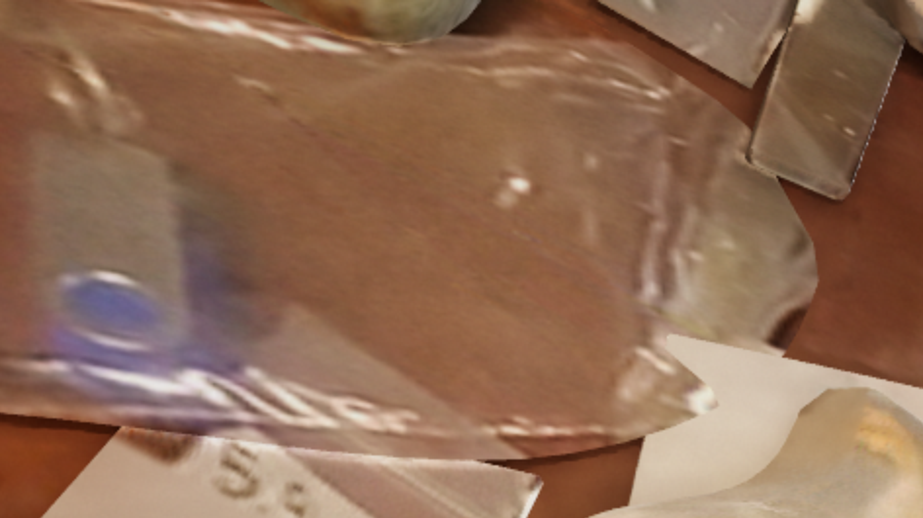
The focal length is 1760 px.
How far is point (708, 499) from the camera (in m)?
0.270
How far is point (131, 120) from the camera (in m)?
0.294
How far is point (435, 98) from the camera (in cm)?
31.7
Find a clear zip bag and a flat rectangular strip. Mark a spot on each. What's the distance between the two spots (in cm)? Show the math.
Clear zip bag: pixel (591, 217), depth ≈ 30.9 cm
Flat rectangular strip: pixel (820, 126), depth ≈ 33.8 cm
Difference in the image plane ≈ 5.1 cm
Depth difference = 33.8 − 30.9 = 2.9 cm
Distance = √(difference in the image plane² + depth difference²) = √(5.1² + 2.9²) = 5.9 cm
